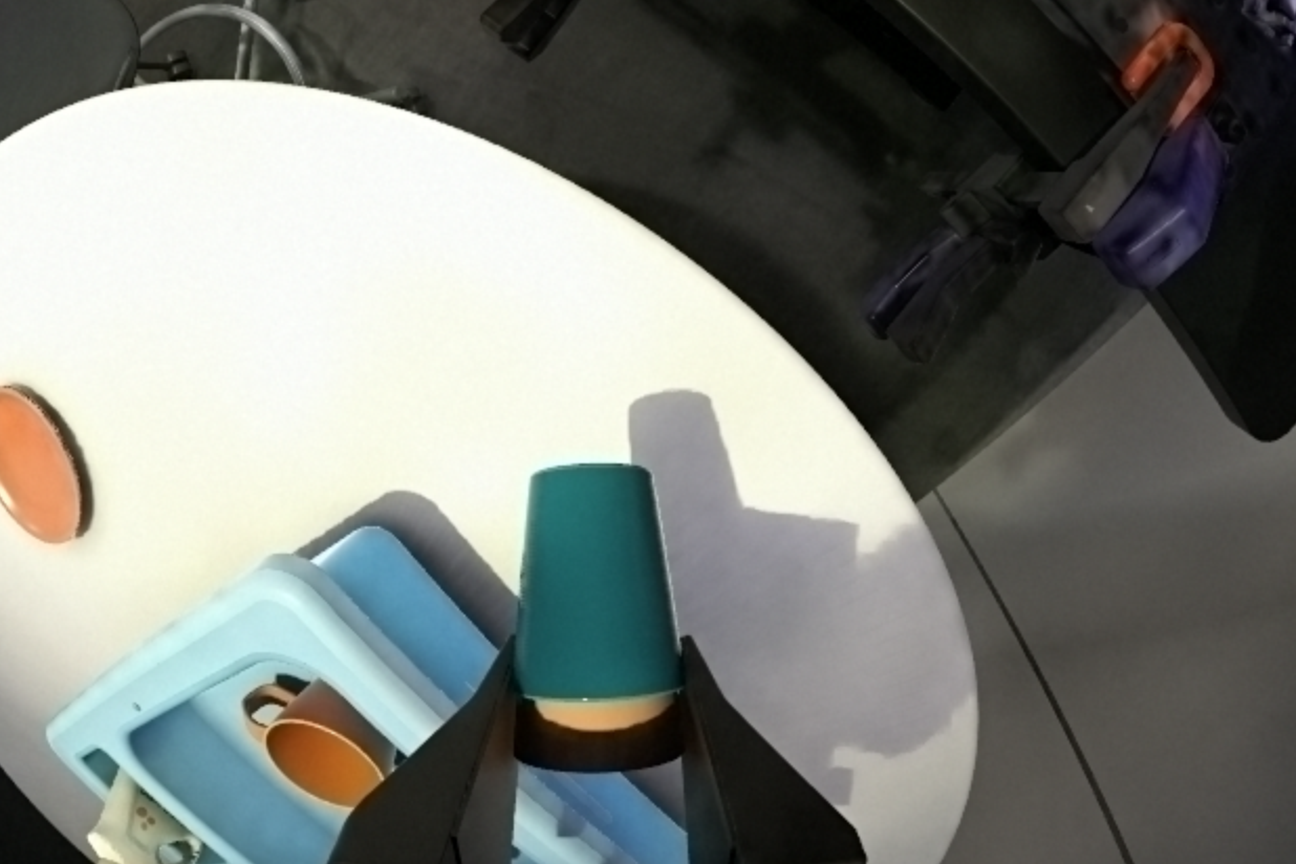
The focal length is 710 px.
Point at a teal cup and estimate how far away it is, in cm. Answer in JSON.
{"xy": [613, 544], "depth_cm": 15.2}
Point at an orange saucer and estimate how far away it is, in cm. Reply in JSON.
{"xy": [40, 489], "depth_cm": 32.4}
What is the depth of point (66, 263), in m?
0.277
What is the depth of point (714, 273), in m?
1.313
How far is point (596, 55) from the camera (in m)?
1.191
